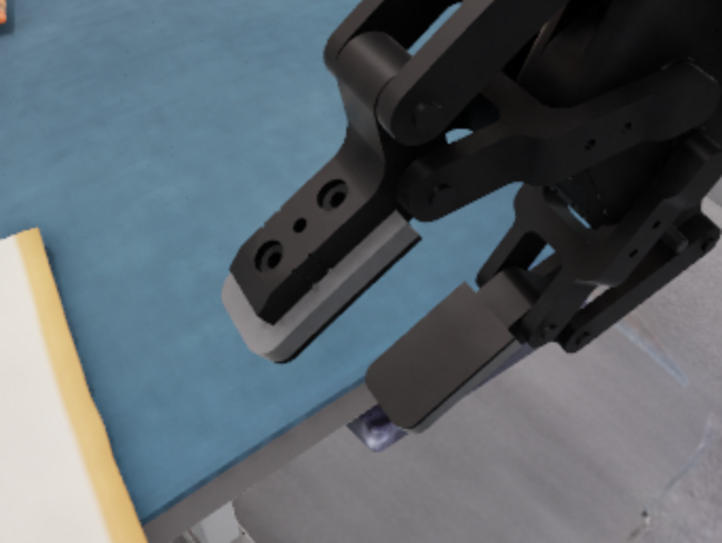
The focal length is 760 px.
**Give the depth of the surface at (x=279, y=229) relative to the camera. (Unit: centimeters) No need to be exact.**
14

**Tell me the distance from the viewpoint to the surface at (x=535, y=216). (Unit: centimeters) No need to be exact.**
19

**How far into the scene is the surface at (x=267, y=328), counting from the camera (centimeters)? No need to be exact.**
14

